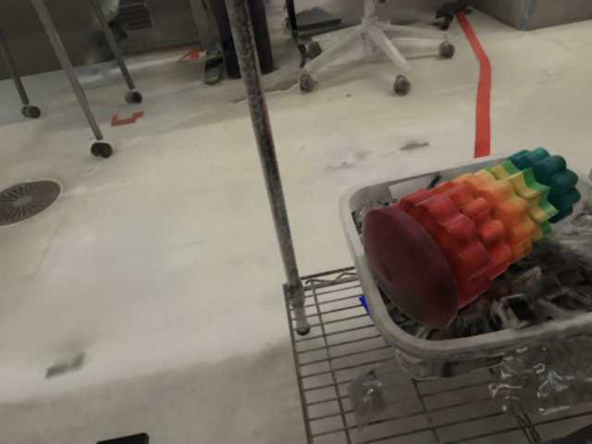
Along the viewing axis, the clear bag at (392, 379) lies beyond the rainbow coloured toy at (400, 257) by ninety-two millimetres.
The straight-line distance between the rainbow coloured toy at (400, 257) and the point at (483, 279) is ninety-three millimetres.
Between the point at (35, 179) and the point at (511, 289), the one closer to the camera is the point at (511, 289).
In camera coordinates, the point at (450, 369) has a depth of four hundred ninety-three millimetres.
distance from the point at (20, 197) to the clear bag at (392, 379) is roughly one thousand two hundred ninety-two millimetres
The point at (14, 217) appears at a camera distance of one thousand two hundred two millimetres.
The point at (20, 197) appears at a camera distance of one thousand two hundred eighty-six millimetres.
